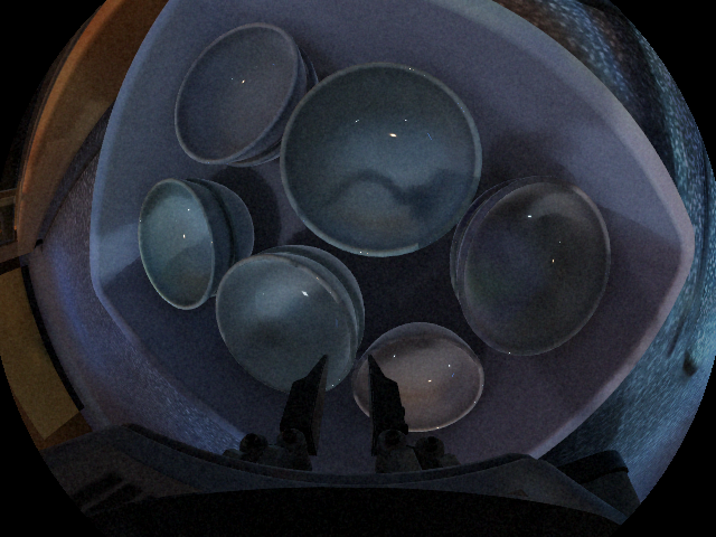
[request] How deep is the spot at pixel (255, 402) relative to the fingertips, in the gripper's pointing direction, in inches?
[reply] 0.9
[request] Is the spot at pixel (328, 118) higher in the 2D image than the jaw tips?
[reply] yes
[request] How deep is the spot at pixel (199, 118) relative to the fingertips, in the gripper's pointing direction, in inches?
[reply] 2.6
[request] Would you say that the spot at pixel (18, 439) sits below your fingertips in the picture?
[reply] yes
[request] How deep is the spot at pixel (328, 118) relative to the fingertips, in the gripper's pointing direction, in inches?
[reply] 1.9
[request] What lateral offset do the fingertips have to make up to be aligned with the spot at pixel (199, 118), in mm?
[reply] 127 to the left
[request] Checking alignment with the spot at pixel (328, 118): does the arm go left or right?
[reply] left
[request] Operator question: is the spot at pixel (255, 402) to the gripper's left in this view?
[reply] yes
